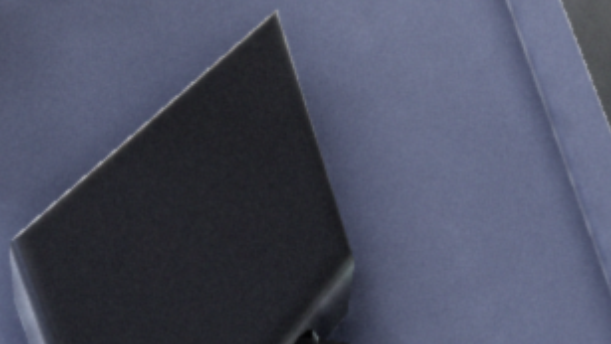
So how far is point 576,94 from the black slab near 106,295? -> around 16.4 cm
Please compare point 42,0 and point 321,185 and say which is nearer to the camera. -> point 321,185
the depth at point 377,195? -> around 49.4 cm
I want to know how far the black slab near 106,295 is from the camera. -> around 42.7 cm
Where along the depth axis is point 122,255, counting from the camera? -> around 43.5 cm
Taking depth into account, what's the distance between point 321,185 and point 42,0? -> around 12.7 cm
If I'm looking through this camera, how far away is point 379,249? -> around 48.0 cm
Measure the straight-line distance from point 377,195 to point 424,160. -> around 2.0 cm
